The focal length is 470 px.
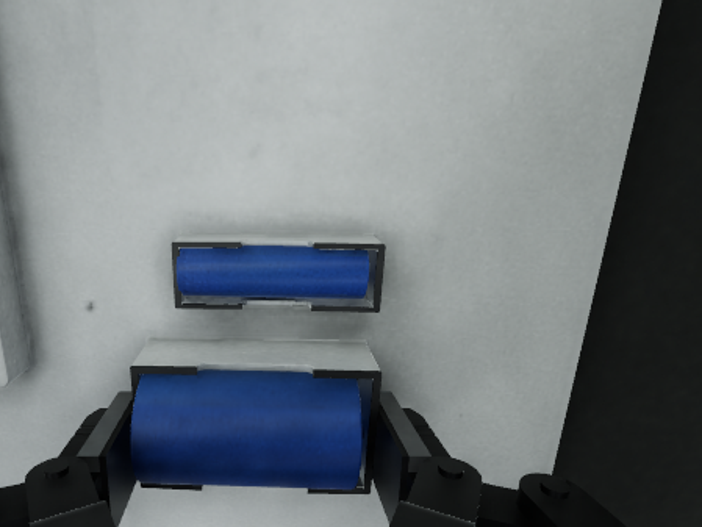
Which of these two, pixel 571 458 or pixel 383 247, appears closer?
pixel 383 247

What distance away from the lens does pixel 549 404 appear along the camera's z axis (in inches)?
6.25

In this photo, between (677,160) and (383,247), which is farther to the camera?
(677,160)

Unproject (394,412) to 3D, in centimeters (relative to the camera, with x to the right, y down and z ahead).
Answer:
(1.0, 4.0, 12.8)

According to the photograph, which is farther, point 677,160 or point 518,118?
point 677,160

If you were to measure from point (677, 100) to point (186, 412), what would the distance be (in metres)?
0.179

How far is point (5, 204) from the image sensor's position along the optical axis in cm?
11.7

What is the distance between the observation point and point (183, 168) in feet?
0.408

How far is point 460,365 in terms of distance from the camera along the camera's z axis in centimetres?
15.1

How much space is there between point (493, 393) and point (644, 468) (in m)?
0.095

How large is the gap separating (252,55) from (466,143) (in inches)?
2.35

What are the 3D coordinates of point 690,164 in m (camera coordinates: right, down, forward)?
(0.107, -0.031, 0.184)

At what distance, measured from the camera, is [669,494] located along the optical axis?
21.1 cm

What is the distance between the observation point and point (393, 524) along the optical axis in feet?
0.250

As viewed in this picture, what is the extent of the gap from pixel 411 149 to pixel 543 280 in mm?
54

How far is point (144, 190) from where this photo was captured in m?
0.124

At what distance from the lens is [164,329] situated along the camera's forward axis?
0.439ft
